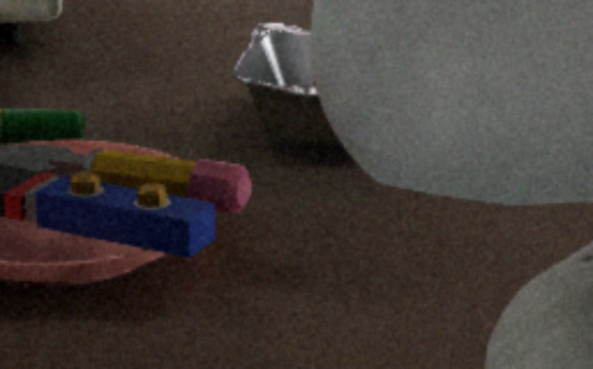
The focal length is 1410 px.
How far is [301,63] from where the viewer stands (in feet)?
3.690

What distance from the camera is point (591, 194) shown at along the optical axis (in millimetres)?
464

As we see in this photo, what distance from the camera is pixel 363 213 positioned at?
922 millimetres

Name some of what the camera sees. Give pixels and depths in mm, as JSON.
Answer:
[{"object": "blue handle", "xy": [118, 222], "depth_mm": 786}, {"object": "pommel", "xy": [222, 192], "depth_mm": 816}]

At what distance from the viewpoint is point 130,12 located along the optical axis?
53.13 inches

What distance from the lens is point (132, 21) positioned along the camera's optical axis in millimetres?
1323

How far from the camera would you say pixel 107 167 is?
85.2cm

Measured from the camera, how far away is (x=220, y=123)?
42.26 inches

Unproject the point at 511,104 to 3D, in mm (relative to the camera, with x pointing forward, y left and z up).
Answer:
(428, -63, 23)

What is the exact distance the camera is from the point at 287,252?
861 millimetres
